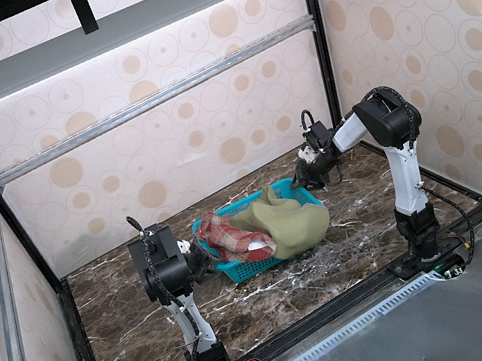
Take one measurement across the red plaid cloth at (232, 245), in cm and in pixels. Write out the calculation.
True size ~ 9.2 cm
Opposite edges: (226, 260), (240, 229)
Size in pixels = sqrt((240 - 226)**2 + (260 - 229)**2) = 34 px
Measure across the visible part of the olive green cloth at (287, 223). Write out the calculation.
True size ~ 20.5 cm
Opposite edges: (254, 201), (317, 244)
Size in pixels = sqrt((317 - 254)**2 + (244 - 201)**2) = 76 px
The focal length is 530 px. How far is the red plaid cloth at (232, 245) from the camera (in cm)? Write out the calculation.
Depth = focal length * true size / size in pixels = 530 * 9.2 / 34 = 143.4 cm
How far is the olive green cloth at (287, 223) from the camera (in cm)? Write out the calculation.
Depth = focal length * true size / size in pixels = 530 * 20.5 / 76 = 143.0 cm
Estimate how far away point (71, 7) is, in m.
1.508
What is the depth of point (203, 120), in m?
1.826
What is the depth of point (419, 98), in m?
1.575
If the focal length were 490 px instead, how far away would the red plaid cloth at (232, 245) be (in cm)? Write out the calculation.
Depth = focal length * true size / size in pixels = 490 * 9.2 / 34 = 132.6 cm
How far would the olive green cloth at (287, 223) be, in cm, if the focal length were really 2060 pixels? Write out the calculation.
Depth = focal length * true size / size in pixels = 2060 * 20.5 / 76 = 555.7 cm
